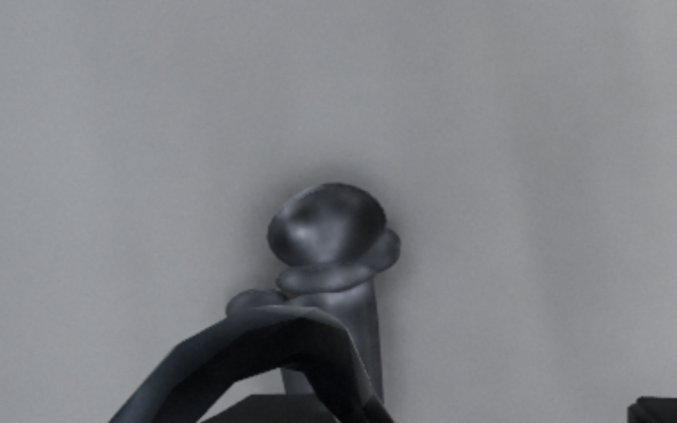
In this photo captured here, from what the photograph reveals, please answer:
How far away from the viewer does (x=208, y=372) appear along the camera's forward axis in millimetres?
78

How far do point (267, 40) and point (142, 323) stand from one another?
0.053m

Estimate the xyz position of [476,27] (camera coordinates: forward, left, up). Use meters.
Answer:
(0.222, -0.023, 0.031)

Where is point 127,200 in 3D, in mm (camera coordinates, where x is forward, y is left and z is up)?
(228, 36, 2)

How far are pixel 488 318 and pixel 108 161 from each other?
0.070m

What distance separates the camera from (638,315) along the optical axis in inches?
8.72

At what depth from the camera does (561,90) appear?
0.222m

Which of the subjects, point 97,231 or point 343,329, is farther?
point 97,231

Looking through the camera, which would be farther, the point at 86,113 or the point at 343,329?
the point at 86,113

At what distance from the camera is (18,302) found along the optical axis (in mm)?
230

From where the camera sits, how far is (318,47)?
0.225 m

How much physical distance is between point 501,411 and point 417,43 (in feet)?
0.208

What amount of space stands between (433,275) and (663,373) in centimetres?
4.2

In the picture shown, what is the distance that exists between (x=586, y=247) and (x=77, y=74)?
9.1 cm

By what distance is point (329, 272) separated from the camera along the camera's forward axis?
0.219 metres

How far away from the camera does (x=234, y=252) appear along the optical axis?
22.7 cm

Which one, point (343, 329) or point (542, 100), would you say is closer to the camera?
point (343, 329)

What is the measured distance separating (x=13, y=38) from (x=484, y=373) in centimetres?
9.8

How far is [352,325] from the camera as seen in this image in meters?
0.221

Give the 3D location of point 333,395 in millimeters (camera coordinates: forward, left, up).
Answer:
(87, 0, -12)

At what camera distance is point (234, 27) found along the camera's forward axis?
0.740 ft
